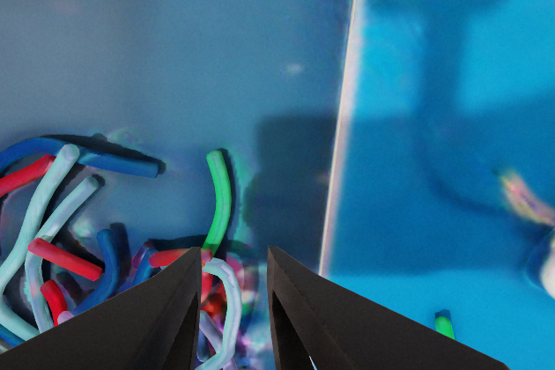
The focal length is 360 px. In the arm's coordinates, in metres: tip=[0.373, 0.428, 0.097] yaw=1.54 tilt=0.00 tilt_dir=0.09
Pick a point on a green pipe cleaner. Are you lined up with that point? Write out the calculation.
Green pipe cleaner: at (222, 183)
Where the gripper would land: (233, 210)
Gap right in the image: about -0.004 m
Gap up in the image: about 0.015 m
Image right, in the arm's axes = (cos(yaw), sin(yaw)) = (cos(1.54), sin(1.54)) = (0.031, 1.000)
Image up, in the arm's axes = (-sin(yaw), cos(yaw)) = (-1.000, 0.031)
Move = gap right * image right + gap up * image up = -0.004 * (0.031, 1.000) + 0.015 * (-1.000, 0.031) = (-0.015, -0.004) m
New position = tip + move = (0.373, 0.428) + (-0.015, -0.004) = (0.358, 0.424) m
Distance to move = sqrt((-0.015)^2 + (-0.004)^2) = 0.016 m
Lined up (within 0.02 m)? 0.016 < 0.02, so yes
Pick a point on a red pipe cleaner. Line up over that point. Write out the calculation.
Red pipe cleaner: at (19, 175)
Where the gripper would land: (233, 210)
Gap right in the image: about -0.084 m
Gap up in the image: about 0.018 m
Image right, in the arm's axes = (cos(yaw), sin(yaw)) = (cos(1.54), sin(1.54)) = (0.031, 1.000)
Image up, in the arm's axes = (-sin(yaw), cos(yaw)) = (-1.000, 0.031)
Move = gap right * image right + gap up * image up = -0.084 * (0.031, 1.000) + 0.018 * (-1.000, 0.031) = (-0.021, -0.083) m
New position = tip + move = (0.373, 0.428) + (-0.021, -0.083) = (0.352, 0.345) m
Distance to move = sqrt((-0.021)^2 + (-0.083)^2) = 0.086 m
Lined up before moving (within 0.02 m)? 0.086 >= 0.02, so no
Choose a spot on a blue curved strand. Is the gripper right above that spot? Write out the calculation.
Blue curved strand: at (10, 152)
Where the gripper would land: (233, 210)
Gap right in the image: about -0.086 m
Gap up in the image: about 0.027 m
Image right, in the arm's axes = (cos(yaw), sin(yaw)) = (cos(1.54), sin(1.54)) = (0.031, 1.000)
Image up, in the arm's axes = (-sin(yaw), cos(yaw)) = (-1.000, 0.031)
Move = gap right * image right + gap up * image up = -0.086 * (0.031, 1.000) + 0.027 * (-1.000, 0.031) = (-0.030, -0.085) m
New position = tip + move = (0.373, 0.428) + (-0.030, -0.085) = (0.343, 0.343) m
Distance to move = sqrt((-0.030)^2 + (-0.085)^2) = 0.090 m
Lined up (within 0.02 m)? 0.090 >= 0.02, so no
